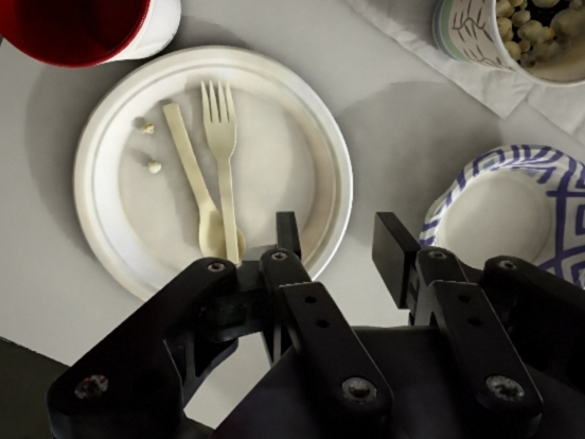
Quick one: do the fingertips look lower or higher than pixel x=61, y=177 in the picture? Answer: lower
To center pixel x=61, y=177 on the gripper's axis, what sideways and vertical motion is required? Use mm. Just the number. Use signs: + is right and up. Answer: [-194, -28]
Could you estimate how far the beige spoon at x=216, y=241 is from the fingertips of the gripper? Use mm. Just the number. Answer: 200
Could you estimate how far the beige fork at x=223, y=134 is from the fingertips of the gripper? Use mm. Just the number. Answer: 182
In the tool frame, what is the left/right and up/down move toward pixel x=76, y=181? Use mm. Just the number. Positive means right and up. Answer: [-173, -25]
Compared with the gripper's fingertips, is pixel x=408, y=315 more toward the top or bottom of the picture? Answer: bottom
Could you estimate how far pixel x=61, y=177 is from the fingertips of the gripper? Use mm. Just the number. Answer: 265
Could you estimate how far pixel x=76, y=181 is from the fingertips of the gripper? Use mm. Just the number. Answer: 235
